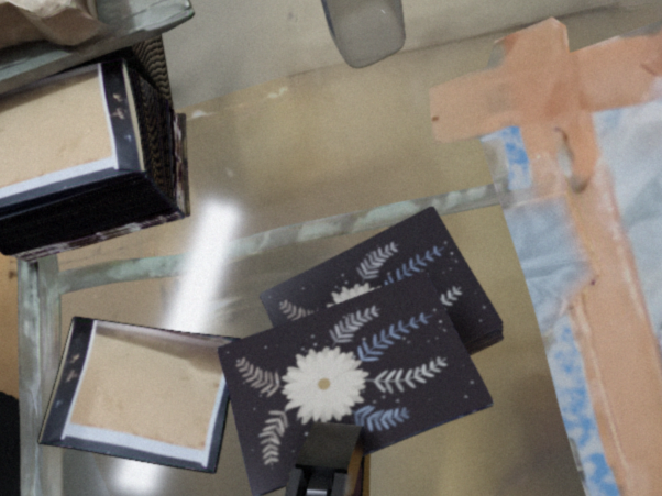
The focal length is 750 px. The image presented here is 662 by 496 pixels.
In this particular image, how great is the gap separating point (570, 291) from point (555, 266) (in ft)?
0.085

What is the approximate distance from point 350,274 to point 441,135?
180 mm

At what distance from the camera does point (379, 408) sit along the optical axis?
0.521m

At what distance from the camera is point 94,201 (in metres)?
0.661

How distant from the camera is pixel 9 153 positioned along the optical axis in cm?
65.7

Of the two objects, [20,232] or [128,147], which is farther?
[20,232]

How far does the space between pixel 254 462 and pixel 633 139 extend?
45.6 centimetres

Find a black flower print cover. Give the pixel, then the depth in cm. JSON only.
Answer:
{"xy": [417, 360], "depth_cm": 53.8}

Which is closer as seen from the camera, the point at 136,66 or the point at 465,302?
the point at 465,302

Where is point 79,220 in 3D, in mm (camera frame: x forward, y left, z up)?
(683, 228, 25)

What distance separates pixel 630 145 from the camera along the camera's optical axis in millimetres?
696

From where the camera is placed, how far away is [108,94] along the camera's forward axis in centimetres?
65.8

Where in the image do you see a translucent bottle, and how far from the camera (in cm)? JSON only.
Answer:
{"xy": [354, 13], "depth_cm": 67.8}

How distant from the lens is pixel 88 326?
72.1cm

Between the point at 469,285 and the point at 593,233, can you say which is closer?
the point at 469,285

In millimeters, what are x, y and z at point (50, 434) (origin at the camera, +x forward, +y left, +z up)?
(692, 257, -171)

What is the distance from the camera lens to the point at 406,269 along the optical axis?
0.643 m

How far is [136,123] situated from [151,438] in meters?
0.279

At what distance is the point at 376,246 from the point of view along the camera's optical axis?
65.4 cm
